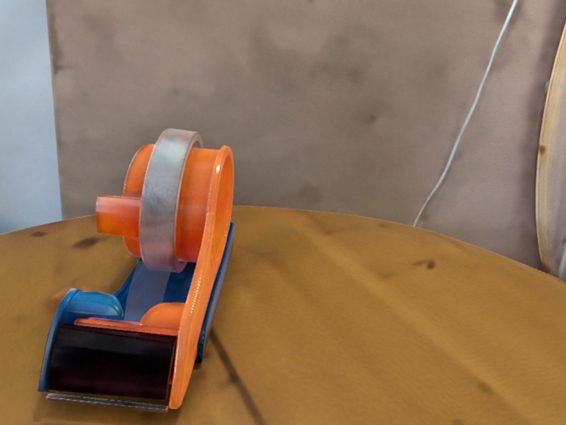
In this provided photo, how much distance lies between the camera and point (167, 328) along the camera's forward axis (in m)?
0.161

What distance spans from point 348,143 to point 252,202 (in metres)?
0.189

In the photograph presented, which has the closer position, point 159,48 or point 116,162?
point 159,48

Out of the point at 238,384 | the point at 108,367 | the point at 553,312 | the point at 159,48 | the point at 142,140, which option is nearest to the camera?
the point at 108,367

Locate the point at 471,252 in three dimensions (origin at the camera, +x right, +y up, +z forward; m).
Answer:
(0.188, -0.039, 0.349)

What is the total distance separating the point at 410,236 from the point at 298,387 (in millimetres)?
222

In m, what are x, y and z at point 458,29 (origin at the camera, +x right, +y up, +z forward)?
(0.293, 0.307, 0.561)

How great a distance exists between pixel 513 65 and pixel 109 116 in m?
0.685

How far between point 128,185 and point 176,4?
0.355 m

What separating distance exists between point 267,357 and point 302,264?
0.324ft

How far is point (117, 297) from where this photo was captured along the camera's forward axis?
21.2 centimetres

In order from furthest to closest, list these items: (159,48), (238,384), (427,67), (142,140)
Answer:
1. (427,67)
2. (142,140)
3. (159,48)
4. (238,384)

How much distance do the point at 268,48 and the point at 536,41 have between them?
505mm

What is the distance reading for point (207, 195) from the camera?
0.198 meters

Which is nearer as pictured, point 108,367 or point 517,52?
point 108,367

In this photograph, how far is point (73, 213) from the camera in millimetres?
503

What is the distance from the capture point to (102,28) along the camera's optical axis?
430mm

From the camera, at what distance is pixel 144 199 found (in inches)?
7.30

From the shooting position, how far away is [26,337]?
0.197m

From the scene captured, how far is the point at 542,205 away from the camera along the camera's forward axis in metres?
0.705

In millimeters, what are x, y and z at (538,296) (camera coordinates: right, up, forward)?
(215, -70, 295)

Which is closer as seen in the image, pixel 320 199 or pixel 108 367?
pixel 108 367

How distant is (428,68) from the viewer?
0.571 meters
